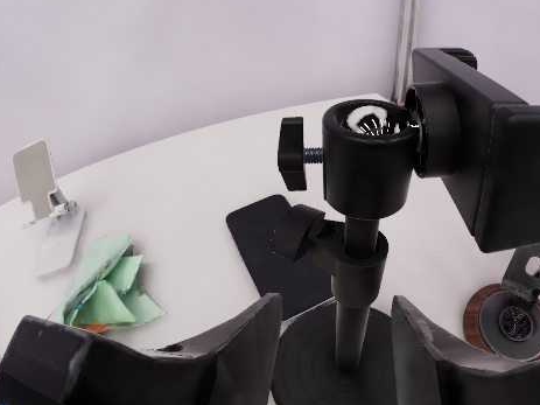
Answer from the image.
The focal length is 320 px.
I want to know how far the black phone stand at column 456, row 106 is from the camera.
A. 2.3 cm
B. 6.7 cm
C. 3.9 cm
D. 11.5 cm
B
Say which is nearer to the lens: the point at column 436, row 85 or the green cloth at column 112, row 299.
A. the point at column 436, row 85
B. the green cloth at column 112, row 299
A
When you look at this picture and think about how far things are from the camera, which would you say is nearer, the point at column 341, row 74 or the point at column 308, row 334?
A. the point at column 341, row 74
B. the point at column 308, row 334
B
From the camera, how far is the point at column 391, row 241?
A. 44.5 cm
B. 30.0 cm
B
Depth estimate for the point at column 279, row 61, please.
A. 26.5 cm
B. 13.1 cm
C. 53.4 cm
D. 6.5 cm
C
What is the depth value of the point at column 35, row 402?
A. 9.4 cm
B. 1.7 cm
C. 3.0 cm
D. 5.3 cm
C
